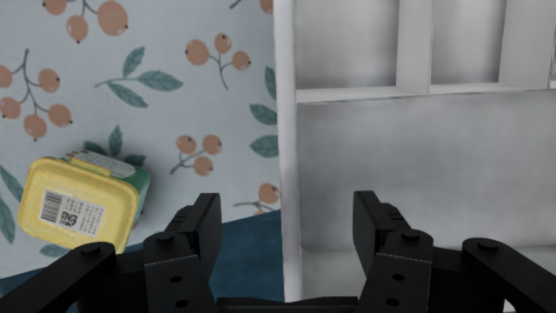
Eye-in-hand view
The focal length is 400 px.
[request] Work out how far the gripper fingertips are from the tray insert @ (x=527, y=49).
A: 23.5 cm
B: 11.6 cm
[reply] B
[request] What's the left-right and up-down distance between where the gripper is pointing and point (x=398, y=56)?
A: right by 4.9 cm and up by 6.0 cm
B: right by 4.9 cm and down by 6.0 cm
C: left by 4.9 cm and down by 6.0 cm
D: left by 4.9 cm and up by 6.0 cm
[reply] A
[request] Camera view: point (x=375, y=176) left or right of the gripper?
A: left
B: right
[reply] B
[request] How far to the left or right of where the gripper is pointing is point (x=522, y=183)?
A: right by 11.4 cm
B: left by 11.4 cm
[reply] A
